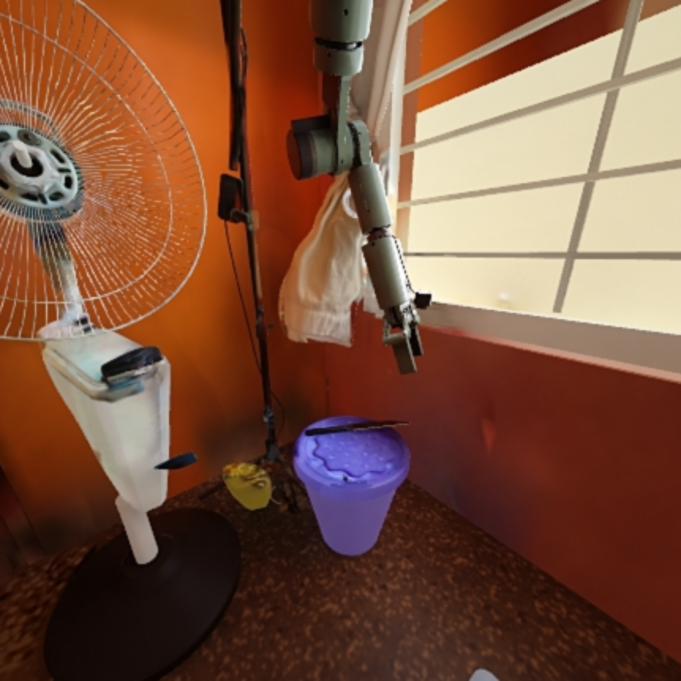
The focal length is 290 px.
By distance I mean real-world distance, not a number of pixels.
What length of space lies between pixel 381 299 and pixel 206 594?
0.58 meters

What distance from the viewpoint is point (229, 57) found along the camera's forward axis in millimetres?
463

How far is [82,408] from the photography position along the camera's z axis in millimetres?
367

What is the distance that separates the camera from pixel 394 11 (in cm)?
51.3

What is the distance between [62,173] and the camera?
1.185ft

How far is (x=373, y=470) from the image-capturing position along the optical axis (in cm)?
50.4

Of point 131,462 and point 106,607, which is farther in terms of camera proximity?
point 106,607

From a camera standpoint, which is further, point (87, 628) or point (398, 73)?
point (398, 73)

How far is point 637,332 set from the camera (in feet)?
1.30

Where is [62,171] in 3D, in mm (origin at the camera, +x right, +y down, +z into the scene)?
(-345, -208, 367)

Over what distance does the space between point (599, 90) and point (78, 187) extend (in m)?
0.70

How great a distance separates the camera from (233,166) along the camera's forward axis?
50.1 cm

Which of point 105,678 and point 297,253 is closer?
point 105,678

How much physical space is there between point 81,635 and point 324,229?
855 millimetres

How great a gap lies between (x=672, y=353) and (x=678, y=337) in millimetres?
21

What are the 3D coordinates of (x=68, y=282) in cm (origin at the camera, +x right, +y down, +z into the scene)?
(-35.5, -7.5, 37.7)

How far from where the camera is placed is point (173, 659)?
396 millimetres
